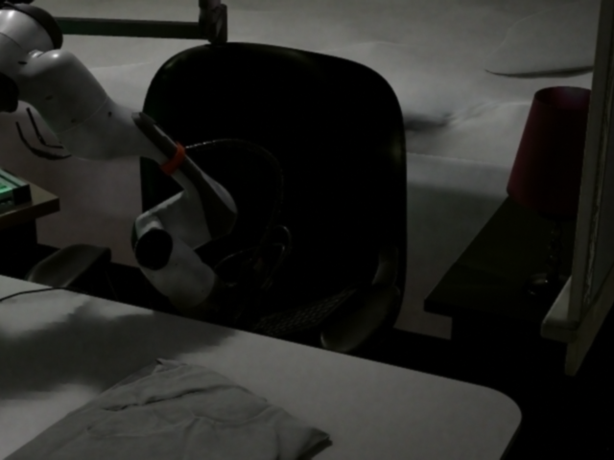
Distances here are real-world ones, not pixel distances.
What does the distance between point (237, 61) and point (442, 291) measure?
57.8 centimetres

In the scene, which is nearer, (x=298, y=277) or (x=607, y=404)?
(x=607, y=404)

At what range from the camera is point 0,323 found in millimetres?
2119

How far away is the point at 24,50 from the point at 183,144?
1.654 ft

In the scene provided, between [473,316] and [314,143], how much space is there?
1.456 feet

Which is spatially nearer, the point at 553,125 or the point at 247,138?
the point at 553,125

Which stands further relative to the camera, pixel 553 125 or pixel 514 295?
pixel 514 295

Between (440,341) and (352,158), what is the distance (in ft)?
2.410

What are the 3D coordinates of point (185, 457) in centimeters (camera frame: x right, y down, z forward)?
(-16.1, 30.3, 174.6)

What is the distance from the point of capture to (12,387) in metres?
1.943

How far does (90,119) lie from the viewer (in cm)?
209.2

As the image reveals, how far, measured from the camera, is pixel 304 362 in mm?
2017

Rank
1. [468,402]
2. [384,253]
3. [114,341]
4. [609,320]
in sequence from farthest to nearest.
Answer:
[384,253] → [609,320] → [114,341] → [468,402]

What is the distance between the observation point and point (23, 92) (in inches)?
82.32

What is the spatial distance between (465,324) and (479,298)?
501 millimetres

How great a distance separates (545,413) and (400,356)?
15.31 inches

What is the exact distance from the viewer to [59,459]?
1.742 m

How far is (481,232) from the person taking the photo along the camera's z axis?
2622 mm

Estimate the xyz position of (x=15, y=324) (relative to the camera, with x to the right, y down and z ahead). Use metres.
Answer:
(-0.470, 0.152, 2.117)

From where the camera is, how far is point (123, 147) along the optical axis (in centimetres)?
212.6

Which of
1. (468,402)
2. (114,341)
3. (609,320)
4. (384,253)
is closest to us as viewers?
(468,402)

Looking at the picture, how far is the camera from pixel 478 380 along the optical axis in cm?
290.3

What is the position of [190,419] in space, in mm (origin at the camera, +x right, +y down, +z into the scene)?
(-163, 265, 1836)
